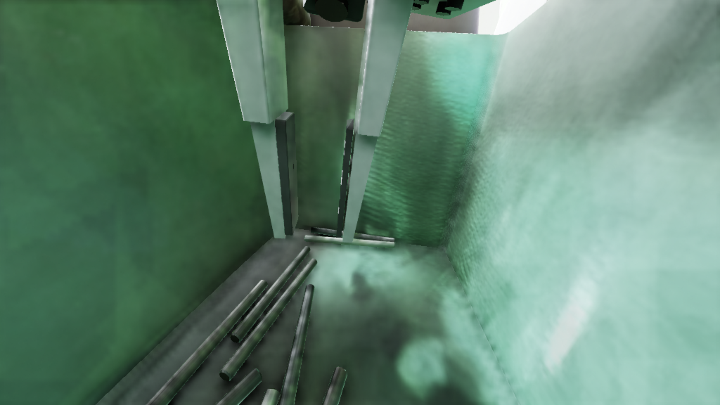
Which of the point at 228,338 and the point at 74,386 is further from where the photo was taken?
the point at 228,338

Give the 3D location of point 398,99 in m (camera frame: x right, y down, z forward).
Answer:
(0.034, -0.091, 0.184)

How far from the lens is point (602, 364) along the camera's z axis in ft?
0.213

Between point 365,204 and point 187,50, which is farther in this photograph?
point 365,204

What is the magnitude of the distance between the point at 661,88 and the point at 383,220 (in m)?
0.174

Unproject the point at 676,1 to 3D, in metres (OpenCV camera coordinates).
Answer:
(0.094, -0.060, 0.062)

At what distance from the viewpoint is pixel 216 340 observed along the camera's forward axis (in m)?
0.103

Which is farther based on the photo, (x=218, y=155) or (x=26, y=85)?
(x=218, y=155)

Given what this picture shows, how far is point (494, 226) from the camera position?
0.134 meters

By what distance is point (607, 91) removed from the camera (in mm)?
77

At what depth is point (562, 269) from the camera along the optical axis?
8.3cm

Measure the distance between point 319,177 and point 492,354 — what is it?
183 mm

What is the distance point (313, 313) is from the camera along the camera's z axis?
12.8 centimetres

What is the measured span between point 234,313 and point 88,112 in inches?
4.17

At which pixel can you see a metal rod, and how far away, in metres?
[297,353], 0.099 metres

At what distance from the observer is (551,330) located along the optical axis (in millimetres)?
84

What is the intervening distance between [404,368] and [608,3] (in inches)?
7.09

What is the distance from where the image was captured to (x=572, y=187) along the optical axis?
0.275ft
